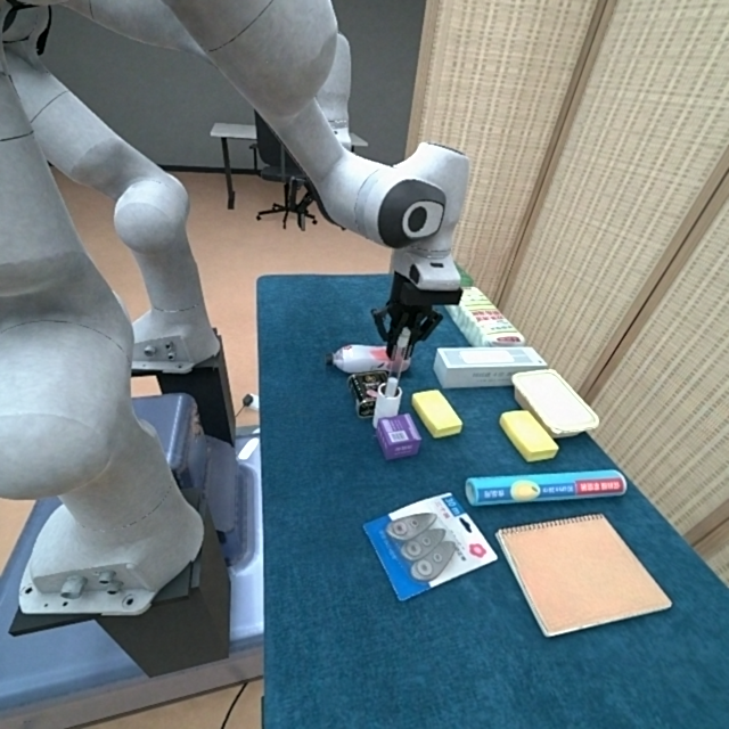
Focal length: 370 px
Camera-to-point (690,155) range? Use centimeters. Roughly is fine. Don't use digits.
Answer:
ninety-three centimetres
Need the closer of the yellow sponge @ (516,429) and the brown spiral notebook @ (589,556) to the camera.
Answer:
the brown spiral notebook
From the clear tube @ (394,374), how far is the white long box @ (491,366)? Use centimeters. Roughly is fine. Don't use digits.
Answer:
thirty centimetres
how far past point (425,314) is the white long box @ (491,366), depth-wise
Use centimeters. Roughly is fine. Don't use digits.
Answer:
twenty-four centimetres
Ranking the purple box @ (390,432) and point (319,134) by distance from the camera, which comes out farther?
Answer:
the purple box @ (390,432)
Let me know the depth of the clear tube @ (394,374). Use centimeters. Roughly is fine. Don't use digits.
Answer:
seventy-two centimetres
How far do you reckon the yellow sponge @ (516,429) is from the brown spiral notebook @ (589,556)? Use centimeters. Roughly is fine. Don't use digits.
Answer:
twenty-five centimetres
